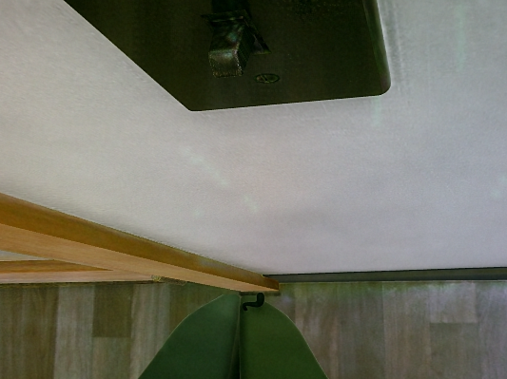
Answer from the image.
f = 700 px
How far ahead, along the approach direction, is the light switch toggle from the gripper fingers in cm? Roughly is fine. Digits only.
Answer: 6
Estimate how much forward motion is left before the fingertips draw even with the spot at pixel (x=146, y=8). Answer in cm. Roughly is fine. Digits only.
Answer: 6
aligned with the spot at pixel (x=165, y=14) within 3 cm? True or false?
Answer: false
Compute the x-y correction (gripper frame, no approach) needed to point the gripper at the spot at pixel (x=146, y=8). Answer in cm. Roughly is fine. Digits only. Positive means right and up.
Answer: [-2, 5]
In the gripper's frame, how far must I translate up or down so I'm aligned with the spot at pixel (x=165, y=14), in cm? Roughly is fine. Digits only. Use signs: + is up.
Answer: 5
